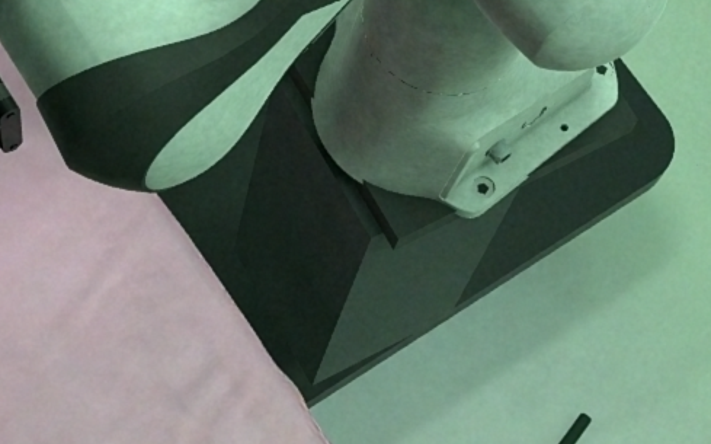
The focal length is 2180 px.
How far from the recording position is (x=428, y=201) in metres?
1.527

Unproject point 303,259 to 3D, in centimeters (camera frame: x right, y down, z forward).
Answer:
(-4.1, 3.0, 171.8)

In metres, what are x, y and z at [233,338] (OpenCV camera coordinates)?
(-0.084, 0.080, 1.493)

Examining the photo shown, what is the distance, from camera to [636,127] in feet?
7.287

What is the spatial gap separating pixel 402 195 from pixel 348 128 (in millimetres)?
64

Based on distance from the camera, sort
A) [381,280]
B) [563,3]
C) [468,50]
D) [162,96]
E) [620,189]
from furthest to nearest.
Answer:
[620,189] → [381,280] → [468,50] → [563,3] → [162,96]

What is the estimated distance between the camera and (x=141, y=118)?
92.5cm

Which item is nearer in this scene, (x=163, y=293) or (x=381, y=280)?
(x=163, y=293)

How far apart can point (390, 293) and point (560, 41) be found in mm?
549

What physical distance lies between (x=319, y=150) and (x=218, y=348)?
166mm

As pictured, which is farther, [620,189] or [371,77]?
[620,189]

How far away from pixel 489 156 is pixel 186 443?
0.289 metres

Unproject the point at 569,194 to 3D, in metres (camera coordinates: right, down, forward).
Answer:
(0.214, -0.028, 2.184)

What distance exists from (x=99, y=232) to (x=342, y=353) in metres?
0.365

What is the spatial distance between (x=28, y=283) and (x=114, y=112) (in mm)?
584

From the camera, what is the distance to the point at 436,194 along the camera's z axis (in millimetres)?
1521

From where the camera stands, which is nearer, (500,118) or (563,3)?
(563,3)

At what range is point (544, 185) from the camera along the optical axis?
7.165 feet

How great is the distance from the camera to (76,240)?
150.3cm

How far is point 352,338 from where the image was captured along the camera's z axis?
1.788 meters

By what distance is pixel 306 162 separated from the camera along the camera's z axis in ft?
5.233

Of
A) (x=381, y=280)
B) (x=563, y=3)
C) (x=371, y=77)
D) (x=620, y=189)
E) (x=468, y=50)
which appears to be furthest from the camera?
(x=620, y=189)

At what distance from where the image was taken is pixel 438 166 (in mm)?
1488
